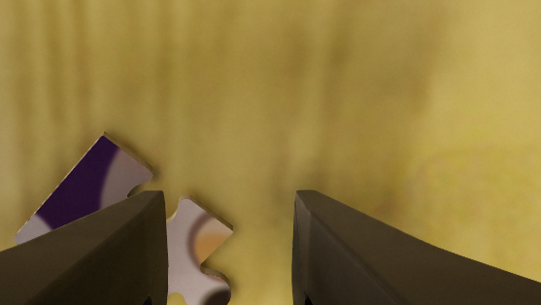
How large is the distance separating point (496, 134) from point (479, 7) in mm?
25

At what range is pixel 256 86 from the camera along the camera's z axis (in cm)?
10.9

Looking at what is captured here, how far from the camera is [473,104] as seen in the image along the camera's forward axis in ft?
0.369

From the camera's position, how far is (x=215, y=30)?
10.4 centimetres

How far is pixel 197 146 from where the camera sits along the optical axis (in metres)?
0.113

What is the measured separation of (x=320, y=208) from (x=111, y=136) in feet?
0.190

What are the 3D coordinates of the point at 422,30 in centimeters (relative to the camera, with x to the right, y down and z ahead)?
(2.6, -2.1, 10.6)

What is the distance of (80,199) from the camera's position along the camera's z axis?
0.372ft

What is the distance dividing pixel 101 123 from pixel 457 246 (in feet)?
0.243

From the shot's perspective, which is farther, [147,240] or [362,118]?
[362,118]

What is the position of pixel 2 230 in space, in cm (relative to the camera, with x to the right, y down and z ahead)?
(-5.3, 1.5, 11.8)

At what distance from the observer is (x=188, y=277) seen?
0.402 feet

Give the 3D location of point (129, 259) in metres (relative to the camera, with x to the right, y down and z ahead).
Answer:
(-0.013, 0.010, 0.056)

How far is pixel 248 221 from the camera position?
0.396 ft

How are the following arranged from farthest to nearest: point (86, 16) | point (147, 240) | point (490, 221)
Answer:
point (490, 221) > point (86, 16) > point (147, 240)

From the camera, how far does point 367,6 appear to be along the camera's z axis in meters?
0.103

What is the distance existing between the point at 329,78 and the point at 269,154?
0.060ft

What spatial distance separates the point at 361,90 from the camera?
0.110m

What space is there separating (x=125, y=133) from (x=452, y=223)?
6.6cm

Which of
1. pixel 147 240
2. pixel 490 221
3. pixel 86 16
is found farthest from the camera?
pixel 490 221

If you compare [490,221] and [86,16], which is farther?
[490,221]

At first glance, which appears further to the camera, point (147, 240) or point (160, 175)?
point (160, 175)
